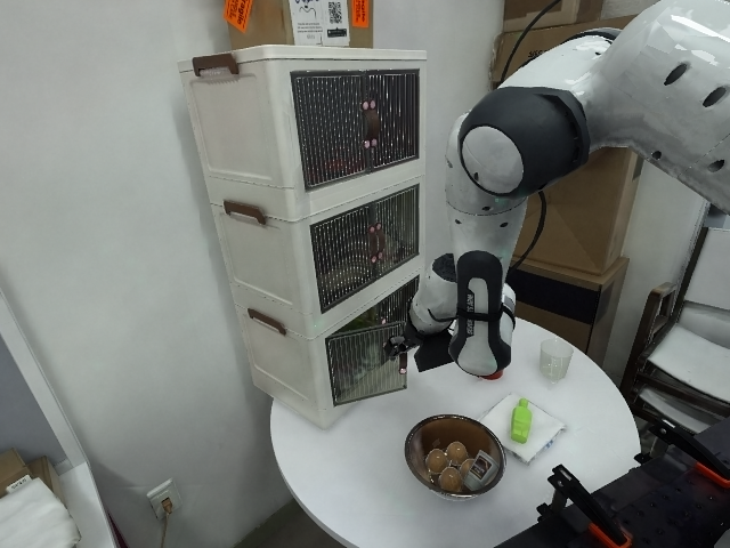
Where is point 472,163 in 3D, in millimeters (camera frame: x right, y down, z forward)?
(103, -105, 372)

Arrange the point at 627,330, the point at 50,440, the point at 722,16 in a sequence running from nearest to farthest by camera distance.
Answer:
the point at 722,16 < the point at 50,440 < the point at 627,330

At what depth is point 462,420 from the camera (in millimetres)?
863

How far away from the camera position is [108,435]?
970 millimetres

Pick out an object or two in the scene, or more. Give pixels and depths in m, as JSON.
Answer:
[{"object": "chair", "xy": [673, 360], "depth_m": 1.348}, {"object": "white storage cabinet", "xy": [316, 182], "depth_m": 0.749}]

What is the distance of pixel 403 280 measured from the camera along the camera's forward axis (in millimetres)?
1071

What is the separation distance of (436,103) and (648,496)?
1.29m

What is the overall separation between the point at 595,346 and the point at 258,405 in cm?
143.6

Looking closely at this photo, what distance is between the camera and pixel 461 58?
1441 millimetres

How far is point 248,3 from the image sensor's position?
2.414 ft

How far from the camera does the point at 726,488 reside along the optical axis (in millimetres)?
526

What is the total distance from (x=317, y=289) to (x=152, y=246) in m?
0.42

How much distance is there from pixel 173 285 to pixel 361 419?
1.885ft

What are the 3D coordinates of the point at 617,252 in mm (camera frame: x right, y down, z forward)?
(1058, -88, 1632)

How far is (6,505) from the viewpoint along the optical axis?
0.71m

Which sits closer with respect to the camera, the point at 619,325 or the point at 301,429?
the point at 301,429

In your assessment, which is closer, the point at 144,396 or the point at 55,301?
the point at 55,301

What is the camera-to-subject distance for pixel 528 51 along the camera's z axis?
4.683ft
